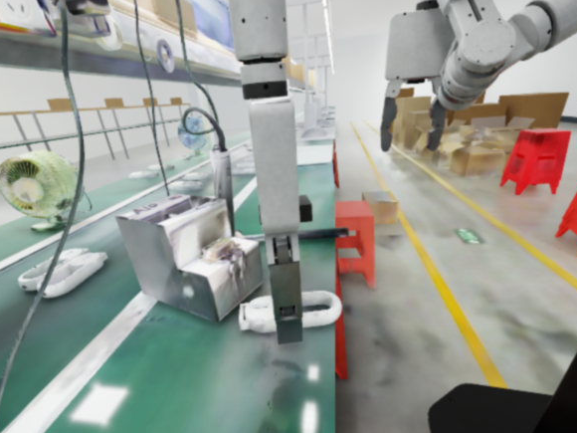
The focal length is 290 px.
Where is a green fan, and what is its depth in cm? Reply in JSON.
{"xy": [39, 189], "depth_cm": 83.1}
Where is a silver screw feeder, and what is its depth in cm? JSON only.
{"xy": [164, 232], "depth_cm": 41.5}
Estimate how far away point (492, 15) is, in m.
0.505
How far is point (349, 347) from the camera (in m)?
1.388
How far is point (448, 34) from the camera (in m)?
0.645
